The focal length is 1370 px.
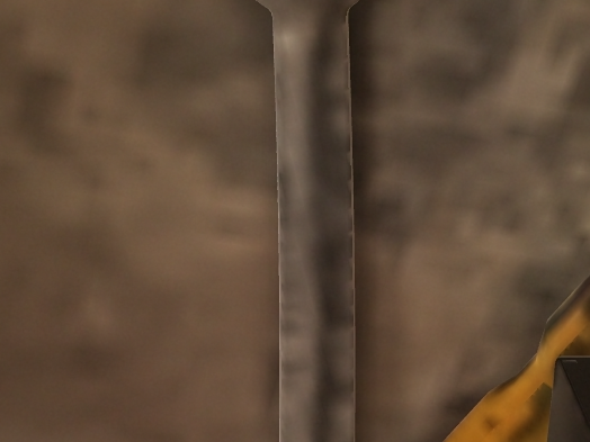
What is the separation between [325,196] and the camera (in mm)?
223

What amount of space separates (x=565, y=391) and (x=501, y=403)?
7.5cm

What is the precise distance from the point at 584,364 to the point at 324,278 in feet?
0.227

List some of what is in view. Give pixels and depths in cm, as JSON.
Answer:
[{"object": "grey combination spanner", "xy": [312, 20], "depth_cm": 20.7}]

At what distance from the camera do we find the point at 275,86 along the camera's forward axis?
0.701 ft

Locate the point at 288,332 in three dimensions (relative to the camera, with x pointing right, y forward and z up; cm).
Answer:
(-0.1, 23.7, -1.9)

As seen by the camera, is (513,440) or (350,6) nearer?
(350,6)

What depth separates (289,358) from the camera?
24.0cm

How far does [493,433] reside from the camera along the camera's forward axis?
0.240 metres

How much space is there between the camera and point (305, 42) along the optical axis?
20.9 centimetres

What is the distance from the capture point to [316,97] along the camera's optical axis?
21.4cm

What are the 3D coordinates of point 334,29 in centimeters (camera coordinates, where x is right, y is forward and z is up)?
(0.6, 20.8, 2.9)

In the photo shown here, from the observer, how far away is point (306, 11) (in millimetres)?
206

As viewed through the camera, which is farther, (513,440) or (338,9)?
(513,440)

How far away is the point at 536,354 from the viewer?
0.239 metres

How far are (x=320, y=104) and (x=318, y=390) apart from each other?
2.24 inches
